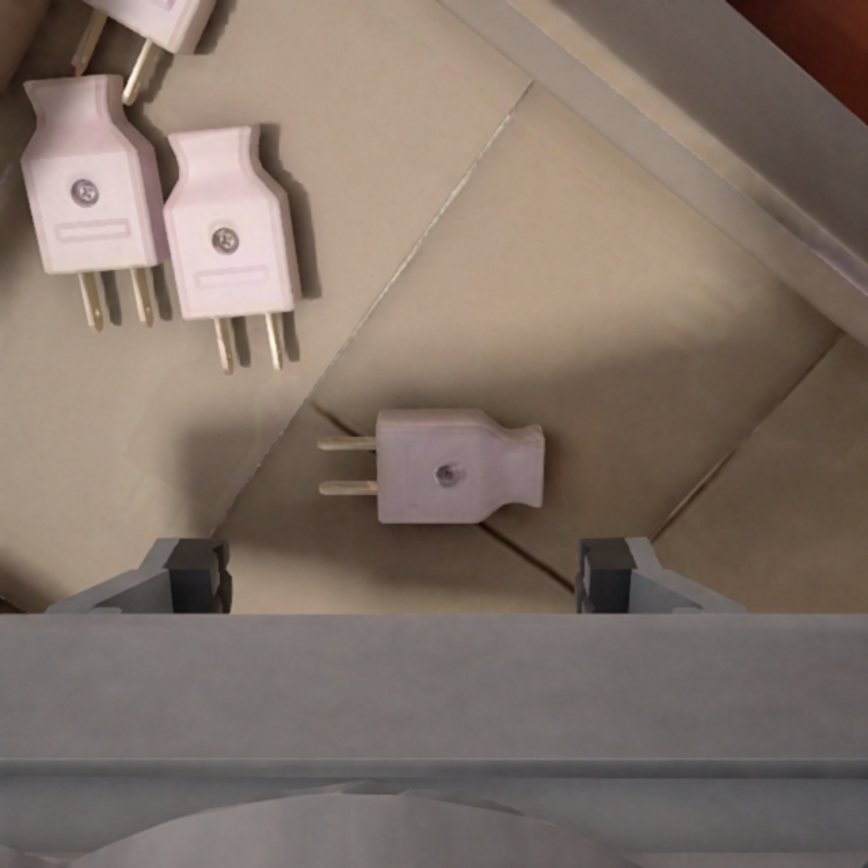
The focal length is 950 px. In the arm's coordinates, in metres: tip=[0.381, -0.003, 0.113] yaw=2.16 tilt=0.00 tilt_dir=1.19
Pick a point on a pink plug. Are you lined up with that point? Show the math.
Pink plug: pixel (410, 483)
Spot straight below the gripper: (407, 495)
Gap right in the image ≈ 0.001 m
Gap up in the image ≈ 0.003 m
Image right, in the arm's axes = (cos(yaw), sin(yaw)) = (cos(2.16), sin(2.16)) = (-0.556, 0.831)
Image up, in the arm's axes = (-sin(yaw), cos(yaw)) = (-0.831, -0.556)
Move = gap right × image right + gap up × image up = 0.001 × (-0.556, 0.831) + 0.003 × (-0.831, -0.556) = (-0.003, -0.001) m
Target = tip + move = (0.381, -0.003) + (-0.003, -0.001) = (0.378, -0.004) m
Distance to move = √((-0.003)² + (-0.001)²) = 0.003 m
Lined up (within 0.02 m)? 0.003 < 0.02, so yes
